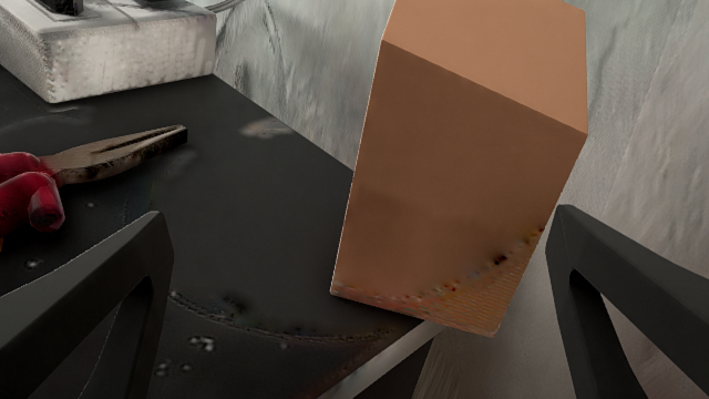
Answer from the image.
Measured from the camera, the farther of point (132, 251) and the red handled pliers at (18, 188) is the red handled pliers at (18, 188).
The segment joining the small brown box at (432, 207) and the red handled pliers at (18, 188) has a length of 16.2cm.
In this photo, of the small brown box at (432, 207) and point (140, 272), the one closer to the camera is point (140, 272).
Point (132, 251) and point (522, 185) sit about 12.5cm from each other.
The range from the camera to point (522, 185) is 18.6cm.
